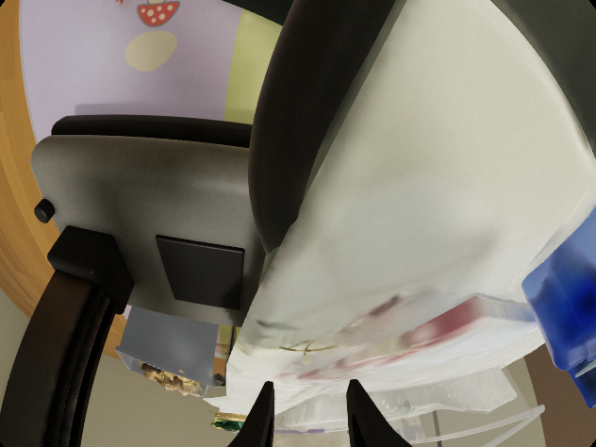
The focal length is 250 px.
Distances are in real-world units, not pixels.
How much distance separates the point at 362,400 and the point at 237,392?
0.19 meters

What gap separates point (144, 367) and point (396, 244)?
960 mm

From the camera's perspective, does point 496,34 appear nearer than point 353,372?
Yes

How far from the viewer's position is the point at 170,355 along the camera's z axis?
699 millimetres

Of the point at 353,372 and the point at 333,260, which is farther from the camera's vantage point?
the point at 353,372

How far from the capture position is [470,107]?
39mm

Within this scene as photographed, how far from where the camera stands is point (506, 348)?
180mm

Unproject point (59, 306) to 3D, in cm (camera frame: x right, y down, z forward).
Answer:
(-38.1, 13.2, 26.3)

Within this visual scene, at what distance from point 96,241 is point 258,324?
410 millimetres

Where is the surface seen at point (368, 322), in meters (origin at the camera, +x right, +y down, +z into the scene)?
(0.029, 0.041, 0.097)

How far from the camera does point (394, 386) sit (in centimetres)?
21.5

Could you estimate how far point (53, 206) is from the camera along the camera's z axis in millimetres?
311

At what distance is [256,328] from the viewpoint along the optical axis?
9.9 cm

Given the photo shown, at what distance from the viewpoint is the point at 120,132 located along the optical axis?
0.33 meters

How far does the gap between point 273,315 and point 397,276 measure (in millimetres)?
46

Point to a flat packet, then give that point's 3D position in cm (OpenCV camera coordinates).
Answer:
(472, 329), at (7.6, 4.6, 8.5)

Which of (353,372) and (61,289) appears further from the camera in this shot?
(61,289)

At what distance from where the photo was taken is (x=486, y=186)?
1.99 inches
